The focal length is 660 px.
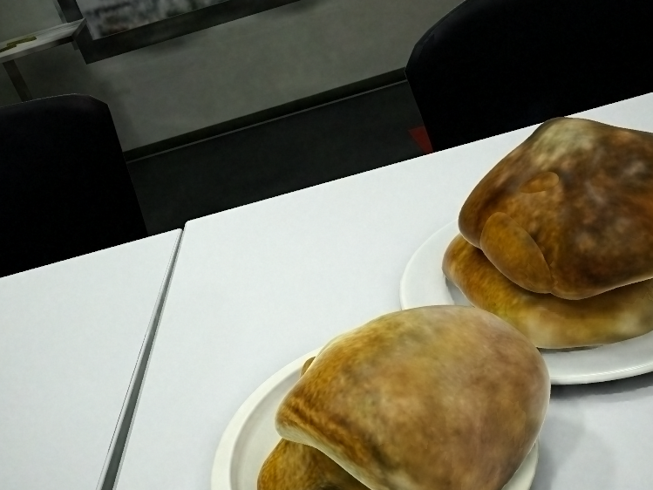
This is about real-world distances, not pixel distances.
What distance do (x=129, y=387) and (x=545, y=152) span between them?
278mm

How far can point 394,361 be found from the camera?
0.774 feet

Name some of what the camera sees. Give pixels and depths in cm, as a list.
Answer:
- light golden bread (446, 429): 22.6 cm
- brown bread (556, 227): 30.3 cm

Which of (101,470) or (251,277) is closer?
(101,470)

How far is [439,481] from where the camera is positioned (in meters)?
0.22

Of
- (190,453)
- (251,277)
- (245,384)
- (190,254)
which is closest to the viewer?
(190,453)

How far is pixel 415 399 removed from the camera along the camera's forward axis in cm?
22.6

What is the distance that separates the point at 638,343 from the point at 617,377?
0.03 meters

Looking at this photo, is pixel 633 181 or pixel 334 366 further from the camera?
pixel 633 181

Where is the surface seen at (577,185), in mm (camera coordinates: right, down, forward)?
(117, -28, 308)

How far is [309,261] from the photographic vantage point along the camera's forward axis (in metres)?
0.48

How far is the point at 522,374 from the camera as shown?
252 mm

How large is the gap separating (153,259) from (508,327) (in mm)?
367

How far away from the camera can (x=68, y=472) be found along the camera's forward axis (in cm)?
35.3

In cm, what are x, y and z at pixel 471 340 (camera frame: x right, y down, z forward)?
(5.5, 3.6, 25.0)

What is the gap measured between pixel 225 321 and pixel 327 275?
3.02 inches

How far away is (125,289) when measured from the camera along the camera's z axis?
52.3 cm

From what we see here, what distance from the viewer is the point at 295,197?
0.59 meters
